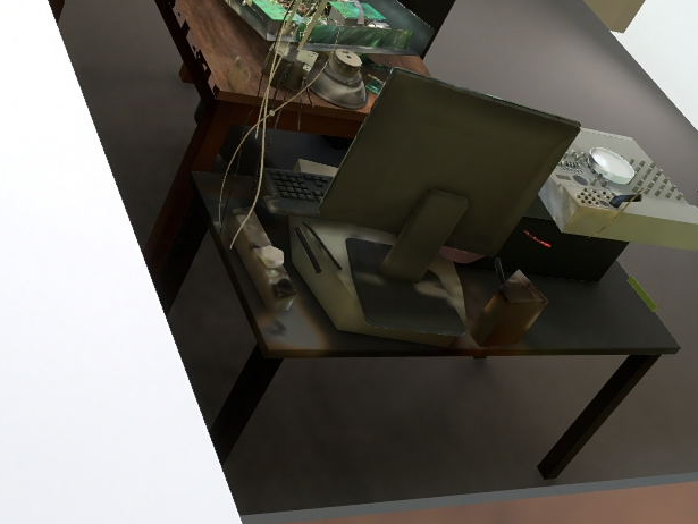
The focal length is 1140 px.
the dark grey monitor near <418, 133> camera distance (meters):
2.10
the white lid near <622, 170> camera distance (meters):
2.55
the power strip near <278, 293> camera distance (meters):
2.19
